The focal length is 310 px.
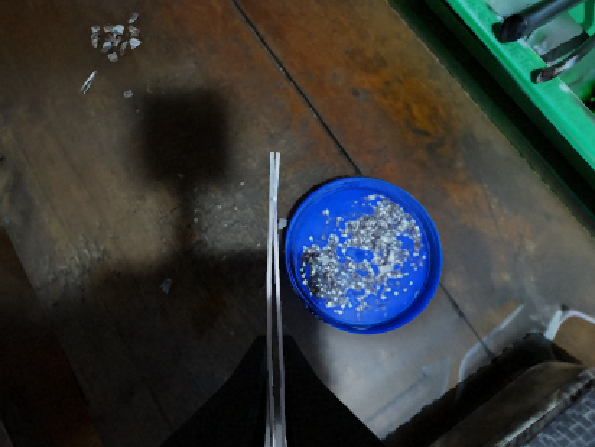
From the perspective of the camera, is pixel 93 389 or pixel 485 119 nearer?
pixel 93 389

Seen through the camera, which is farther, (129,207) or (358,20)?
(358,20)

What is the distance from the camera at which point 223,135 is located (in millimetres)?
185

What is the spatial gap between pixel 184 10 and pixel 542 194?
250mm

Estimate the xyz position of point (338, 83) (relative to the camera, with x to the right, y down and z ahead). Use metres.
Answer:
(0.025, -0.088, 0.197)

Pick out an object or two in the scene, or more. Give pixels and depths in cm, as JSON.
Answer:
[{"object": "blue lid tray", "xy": [348, 193], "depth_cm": 18.0}, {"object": "long nose pliers", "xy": [543, 12], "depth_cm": 15.6}, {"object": "silver tweezers", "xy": [272, 200], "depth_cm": 11.4}]

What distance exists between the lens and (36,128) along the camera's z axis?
0.18 metres

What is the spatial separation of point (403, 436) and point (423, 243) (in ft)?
0.33

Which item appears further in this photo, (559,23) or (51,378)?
(51,378)

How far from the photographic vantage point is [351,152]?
18.8cm

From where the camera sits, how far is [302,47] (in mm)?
201

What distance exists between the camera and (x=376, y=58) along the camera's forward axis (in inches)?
7.94

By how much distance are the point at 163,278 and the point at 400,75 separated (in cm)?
18.9

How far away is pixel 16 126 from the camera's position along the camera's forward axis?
17.9 centimetres

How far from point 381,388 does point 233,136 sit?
0.16 meters

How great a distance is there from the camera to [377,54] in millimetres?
202

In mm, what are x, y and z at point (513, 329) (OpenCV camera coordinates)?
(115, 57, 173)

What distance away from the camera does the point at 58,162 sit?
0.578 feet
